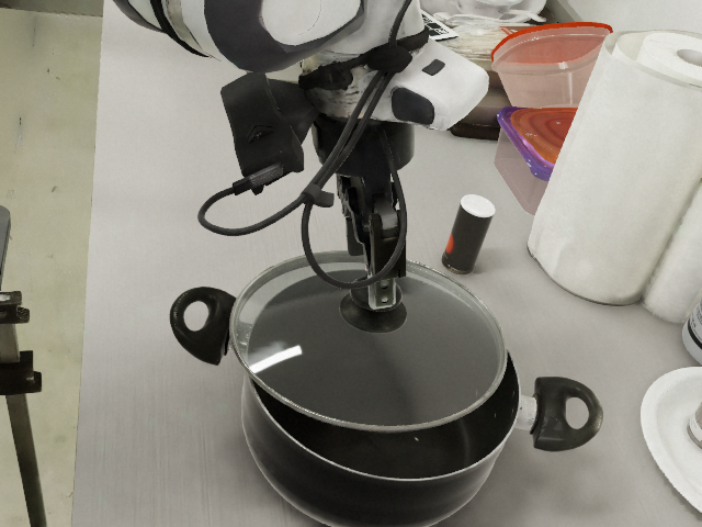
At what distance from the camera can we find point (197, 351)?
70.3cm

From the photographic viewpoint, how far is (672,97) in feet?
2.78

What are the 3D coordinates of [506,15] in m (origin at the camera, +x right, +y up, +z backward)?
(0.271, 0.432, -1.469)

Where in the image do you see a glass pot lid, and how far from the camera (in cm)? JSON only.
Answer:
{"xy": [316, 361], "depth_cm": 67.7}

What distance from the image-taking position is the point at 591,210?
0.95m

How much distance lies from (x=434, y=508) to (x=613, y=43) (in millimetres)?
562

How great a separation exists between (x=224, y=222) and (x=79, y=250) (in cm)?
137.8

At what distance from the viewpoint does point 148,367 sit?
2.659 ft

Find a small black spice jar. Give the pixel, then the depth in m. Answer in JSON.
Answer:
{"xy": [457, 247], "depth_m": 0.979}

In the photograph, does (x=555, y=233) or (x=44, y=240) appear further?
(x=44, y=240)

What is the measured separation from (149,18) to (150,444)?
1.249 feet

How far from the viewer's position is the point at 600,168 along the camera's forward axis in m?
0.92

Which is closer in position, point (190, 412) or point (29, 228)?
point (190, 412)

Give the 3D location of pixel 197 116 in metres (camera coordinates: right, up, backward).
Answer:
(-0.212, 0.202, -1.162)

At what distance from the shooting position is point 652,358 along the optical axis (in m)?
0.95

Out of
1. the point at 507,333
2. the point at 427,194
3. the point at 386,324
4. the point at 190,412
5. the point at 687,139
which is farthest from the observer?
the point at 427,194

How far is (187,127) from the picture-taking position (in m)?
1.14

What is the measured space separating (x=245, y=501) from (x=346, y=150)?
349mm

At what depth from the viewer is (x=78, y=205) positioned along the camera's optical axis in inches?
94.04
